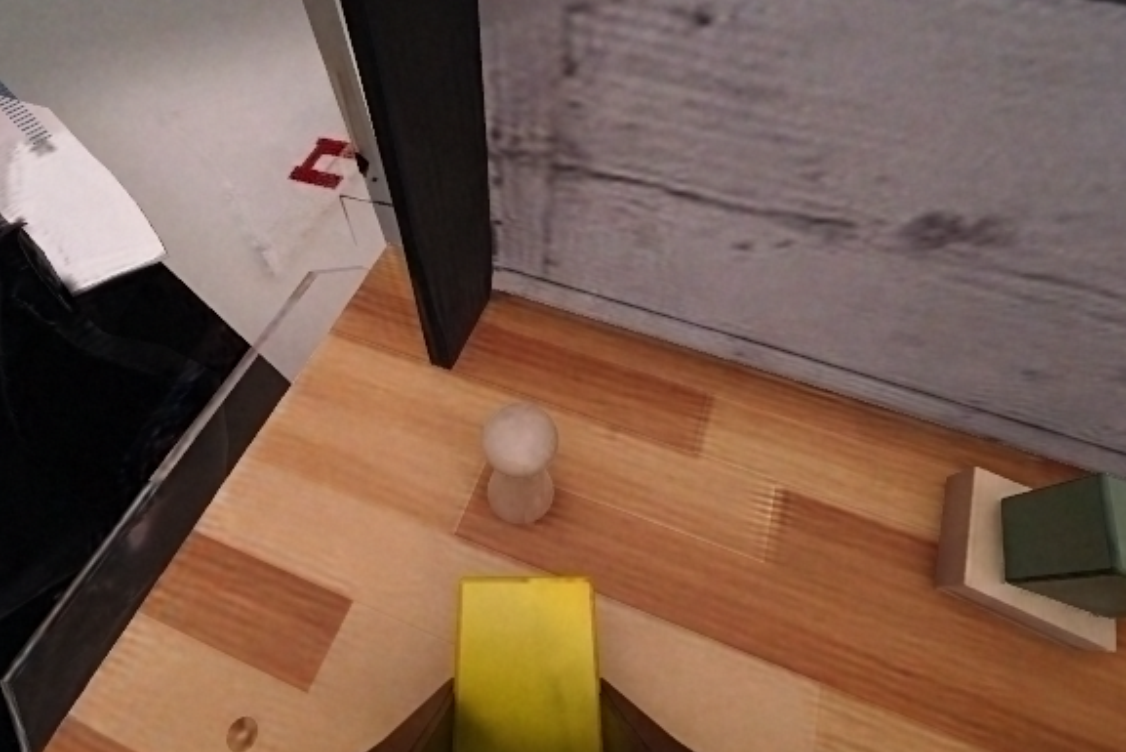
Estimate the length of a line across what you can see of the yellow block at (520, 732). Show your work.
True size: about 2.8 cm
Endpoints: (453, 732), (601, 732)
Size in pixels = 601 - 453 = 148 px
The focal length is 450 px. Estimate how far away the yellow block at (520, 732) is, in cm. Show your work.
Depth = focal length * true size / size in pixels = 450 * 2.8 / 148 = 8.5 cm
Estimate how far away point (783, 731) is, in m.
0.13
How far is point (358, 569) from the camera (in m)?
0.15
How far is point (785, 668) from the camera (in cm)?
14.0
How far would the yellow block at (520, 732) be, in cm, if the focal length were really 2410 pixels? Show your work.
Depth = focal length * true size / size in pixels = 2410 * 2.8 / 148 = 45.6 cm
